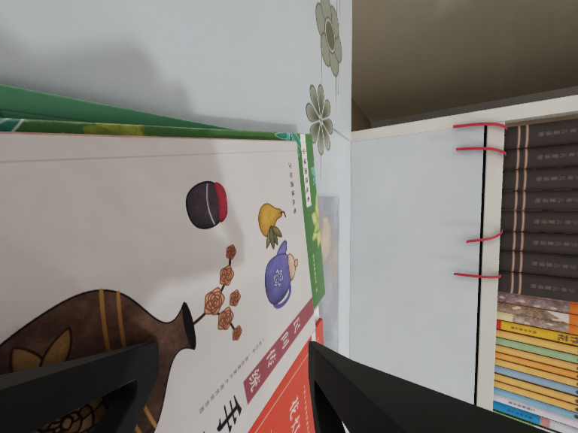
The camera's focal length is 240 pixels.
Q1. Does pixel (417, 237) or pixel (232, 104) sit farther from the camera?
A1. Pixel (417, 237)

Q2. quick q: pixel (149, 428) farther from cam than pixel (307, 13)? Reply YES or NO.
A2. NO

Q3. So how far away from us is pixel (219, 111) in this picture? (in centimetres)
A3. Approx. 15.7 centimetres

